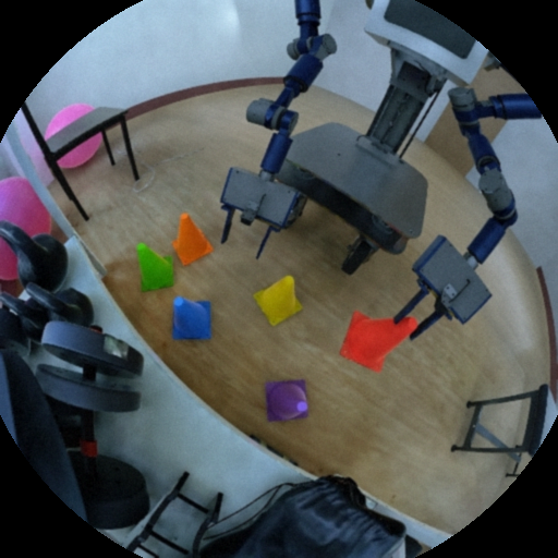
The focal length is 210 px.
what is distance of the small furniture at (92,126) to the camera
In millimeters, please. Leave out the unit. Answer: 472
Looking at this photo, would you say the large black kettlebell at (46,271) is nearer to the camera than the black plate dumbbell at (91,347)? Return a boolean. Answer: false
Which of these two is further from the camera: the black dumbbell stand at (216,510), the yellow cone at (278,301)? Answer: yellow cone
